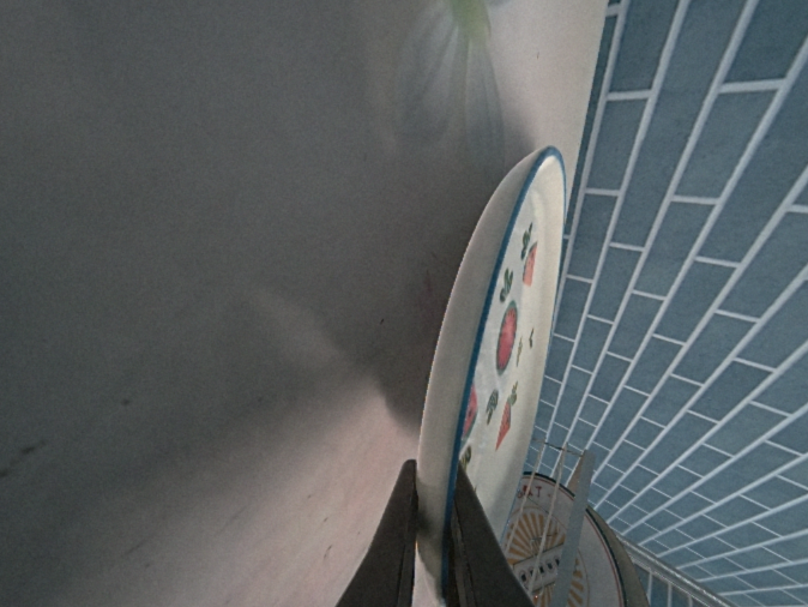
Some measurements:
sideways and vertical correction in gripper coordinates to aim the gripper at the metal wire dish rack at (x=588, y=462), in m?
0.206 to the right, 0.249 down
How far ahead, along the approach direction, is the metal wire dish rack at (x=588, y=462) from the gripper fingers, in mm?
197
